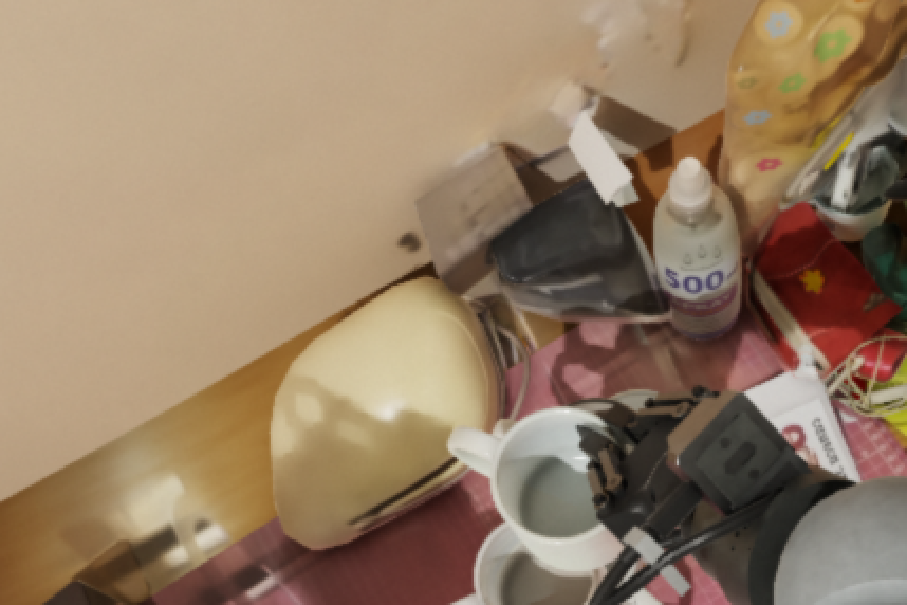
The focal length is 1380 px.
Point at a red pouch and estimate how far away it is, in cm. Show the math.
Location: (798, 295)
Edges: (759, 246), (853, 350)
Apparent size = √((853 - 759)² + (350 - 246)²) = 140 px
Physical size ≈ 11.1 cm
Distance from the camera = focal length · physical size / apparent size = 1380 · 11.1 / 140 = 109.4 cm
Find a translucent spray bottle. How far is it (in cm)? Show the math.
Location: (694, 280)
Edges: (653, 252), (739, 244)
Apparent size = √((739 - 653)² + (252 - 244)²) = 86 px
Physical size ≈ 6.1 cm
Distance from the camera = focal length · physical size / apparent size = 1380 · 6.1 / 86 = 97.9 cm
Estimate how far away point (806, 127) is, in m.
0.95
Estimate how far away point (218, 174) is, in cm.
99.3
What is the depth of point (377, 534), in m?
1.14
